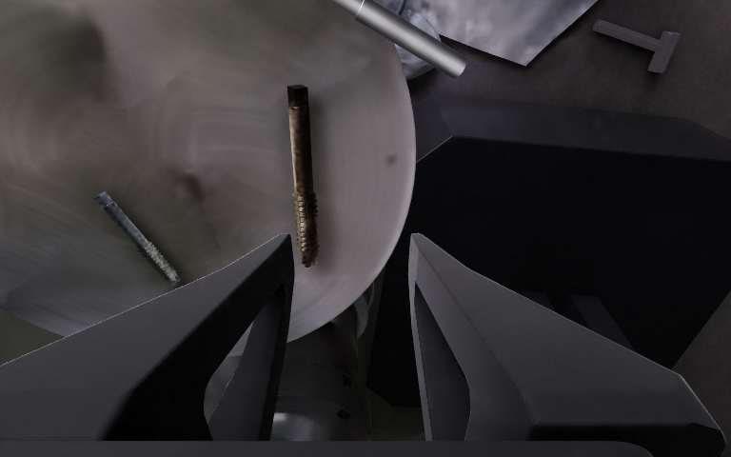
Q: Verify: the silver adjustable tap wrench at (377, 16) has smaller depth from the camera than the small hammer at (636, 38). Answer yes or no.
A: yes
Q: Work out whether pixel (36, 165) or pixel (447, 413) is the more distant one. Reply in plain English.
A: Pixel (36, 165) lies farther out.
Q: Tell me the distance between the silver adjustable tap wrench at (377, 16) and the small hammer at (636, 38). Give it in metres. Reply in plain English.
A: About 0.782 m.
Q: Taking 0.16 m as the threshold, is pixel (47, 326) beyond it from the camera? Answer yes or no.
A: yes
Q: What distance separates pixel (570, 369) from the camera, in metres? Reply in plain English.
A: Around 0.046 m.
